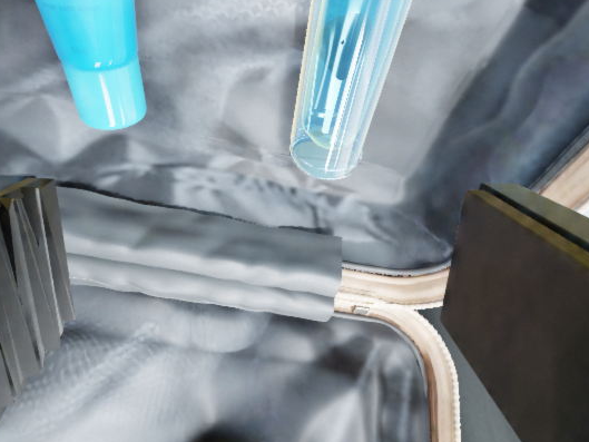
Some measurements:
Question: What is the distance between the camera and the translucent bottle located at (374, 11)?
A. 11.3 cm B. 15.9 cm
Answer: B

Question: Could you tell me how far apart the spot at (541, 217) and the translucent bottle located at (374, 11) really are?
A. 50.7 cm B. 24.4 cm C. 11.8 cm D. 105.3 cm
Answer: C

Question: Please compute the straight-line distance between the spot at (156, 0) and the spot at (285, 35).
A. 9.6 cm B. 5.4 cm C. 3.1 cm D. 1.7 cm
Answer: B

Question: Say how far the spot at (143, 134) is from the spot at (312, 258).
A. 25.8 cm B. 16.8 cm C. 10.9 cm
Answer: C

Question: Compute the depth of the spot at (541, 217) in camera coordinates.
A. 18.8 cm B. 9.2 cm C. 13.1 cm D. 6.4 cm
Answer: D

Question: How distant is the spot at (78, 55) from the spot at (131, 436)?
A. 3.9 cm B. 17.3 cm C. 10.6 cm D. 6.5 cm
Answer: B

Question: Guess how far the spot at (312, 258) is from the lens.
A. 48.4 cm B. 22.7 cm
Answer: B

